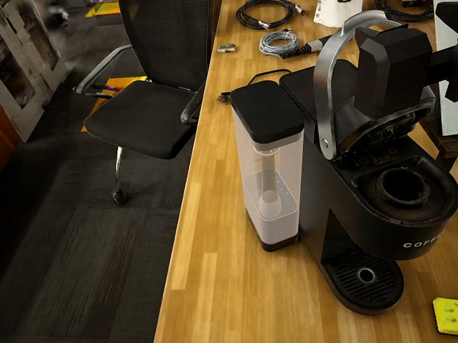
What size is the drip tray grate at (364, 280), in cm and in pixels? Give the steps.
Physical span ≈ 11.0 cm
Edge pixels: (339, 290), (397, 268)
Span in pixels = sqrt((397 - 339)^2 + (290 - 268)^2) = 62 px
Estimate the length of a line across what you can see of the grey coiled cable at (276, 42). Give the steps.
Physical span ≈ 13.9 cm
Edge pixels: (261, 48), (297, 36)
Span in pixels = sqrt((297 - 261)^2 + (48 - 36)^2) = 38 px
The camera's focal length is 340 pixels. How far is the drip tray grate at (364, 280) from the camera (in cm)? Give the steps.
Depth = focal length * physical span / span in pixels = 340 * 11.0 / 62 = 60.3 cm
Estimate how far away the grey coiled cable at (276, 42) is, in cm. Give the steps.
Depth = focal length * physical span / span in pixels = 340 * 13.9 / 38 = 124.4 cm
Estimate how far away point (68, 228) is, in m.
1.70
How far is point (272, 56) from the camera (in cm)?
116.3
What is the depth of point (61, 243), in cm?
164.6
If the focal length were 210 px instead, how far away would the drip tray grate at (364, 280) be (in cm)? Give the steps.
Depth = focal length * physical span / span in pixels = 210 * 11.0 / 62 = 37.3 cm
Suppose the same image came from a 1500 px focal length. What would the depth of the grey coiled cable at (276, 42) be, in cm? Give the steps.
Depth = focal length * physical span / span in pixels = 1500 * 13.9 / 38 = 548.7 cm
